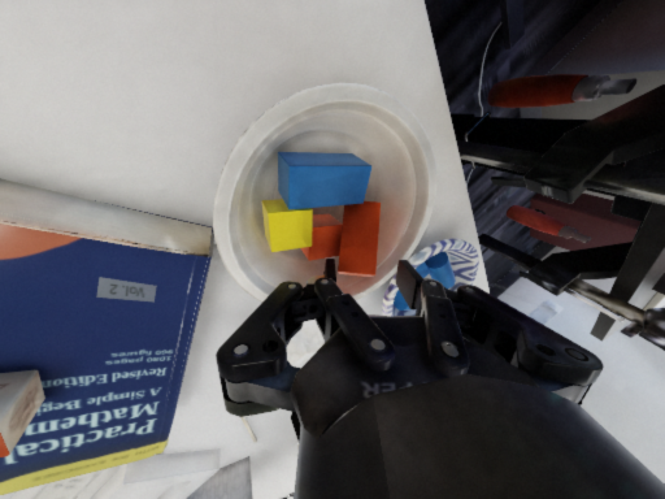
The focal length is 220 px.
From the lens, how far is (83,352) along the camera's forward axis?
0.14 meters

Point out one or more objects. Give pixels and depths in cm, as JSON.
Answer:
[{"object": "yellow block", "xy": [283, 228], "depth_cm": 14.9}, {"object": "blue block", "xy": [326, 183], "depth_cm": 14.7}, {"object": "red block", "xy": [357, 237], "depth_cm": 17.1}]

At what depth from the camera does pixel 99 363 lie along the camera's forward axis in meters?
0.14

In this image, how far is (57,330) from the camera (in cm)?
12.5

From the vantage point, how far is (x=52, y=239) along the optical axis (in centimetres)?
10.3

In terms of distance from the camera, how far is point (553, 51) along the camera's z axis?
1.07 meters

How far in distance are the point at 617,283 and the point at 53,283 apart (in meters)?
0.47

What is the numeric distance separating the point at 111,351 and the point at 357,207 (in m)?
0.20

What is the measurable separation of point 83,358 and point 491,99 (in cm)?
41.7

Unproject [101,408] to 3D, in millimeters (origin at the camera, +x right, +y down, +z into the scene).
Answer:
(-175, 121, 164)

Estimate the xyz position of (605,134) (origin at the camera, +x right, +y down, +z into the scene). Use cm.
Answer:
(19.0, -8.0, 15.0)

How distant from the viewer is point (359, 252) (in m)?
0.17

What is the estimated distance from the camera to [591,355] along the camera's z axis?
3.12 inches

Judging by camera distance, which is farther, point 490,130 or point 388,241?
point 490,130

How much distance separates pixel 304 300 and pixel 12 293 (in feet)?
0.47

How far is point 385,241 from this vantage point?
199 millimetres

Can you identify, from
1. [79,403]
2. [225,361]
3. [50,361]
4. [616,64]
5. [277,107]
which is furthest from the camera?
[616,64]

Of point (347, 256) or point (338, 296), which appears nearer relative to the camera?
point (338, 296)
